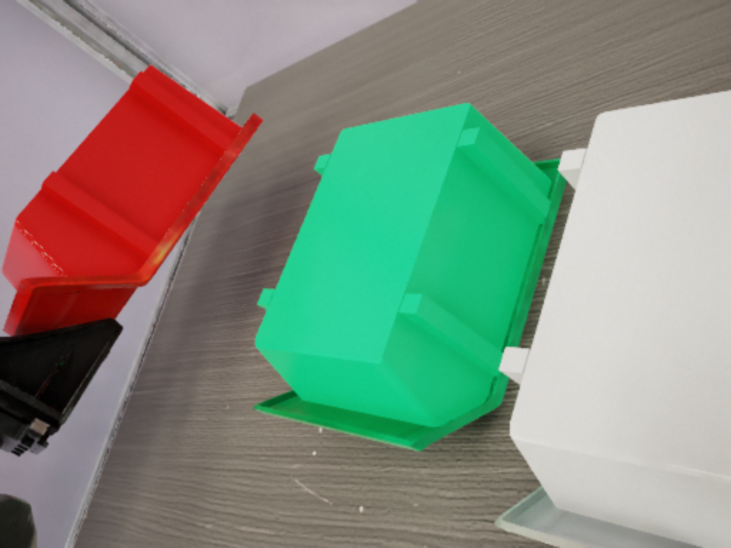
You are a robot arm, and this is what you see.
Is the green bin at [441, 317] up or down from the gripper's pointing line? down
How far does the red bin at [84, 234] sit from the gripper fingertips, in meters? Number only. 0.367
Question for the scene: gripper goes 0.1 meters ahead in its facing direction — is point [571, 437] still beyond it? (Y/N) Y.
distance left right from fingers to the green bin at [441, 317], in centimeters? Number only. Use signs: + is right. 3.2
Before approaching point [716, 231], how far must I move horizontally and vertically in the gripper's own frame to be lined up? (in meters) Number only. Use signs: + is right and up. [0.114, -0.018]
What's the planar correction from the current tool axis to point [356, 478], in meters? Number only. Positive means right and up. [-0.008, -0.195]
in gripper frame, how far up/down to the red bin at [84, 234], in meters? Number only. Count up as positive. -0.072
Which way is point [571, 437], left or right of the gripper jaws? right
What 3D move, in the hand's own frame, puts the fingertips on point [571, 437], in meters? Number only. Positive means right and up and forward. [0.066, -0.081, 0.132]
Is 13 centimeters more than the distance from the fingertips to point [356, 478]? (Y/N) N.
